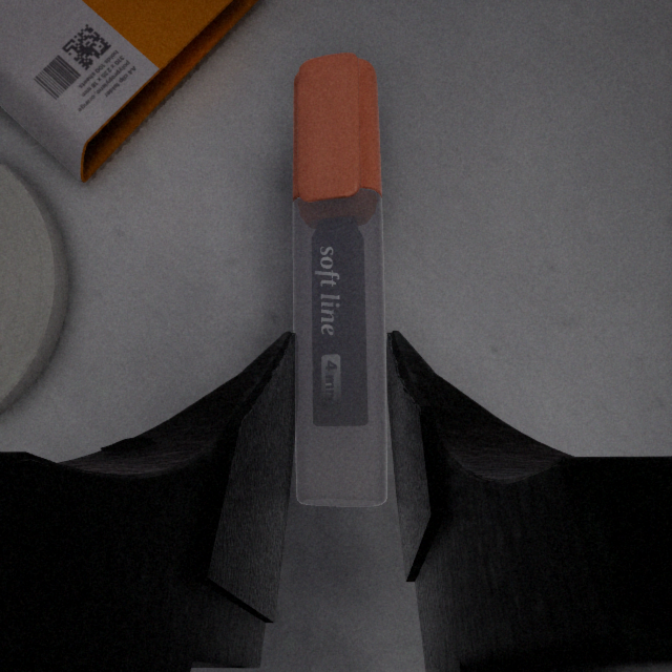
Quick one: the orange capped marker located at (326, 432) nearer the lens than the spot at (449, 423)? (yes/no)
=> No
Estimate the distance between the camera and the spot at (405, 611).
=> 17.6 centimeters
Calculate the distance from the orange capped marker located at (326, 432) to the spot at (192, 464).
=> 7.0 centimeters
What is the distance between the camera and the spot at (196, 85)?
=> 19.7 centimeters
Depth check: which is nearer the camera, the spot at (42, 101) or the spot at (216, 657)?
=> The spot at (216, 657)
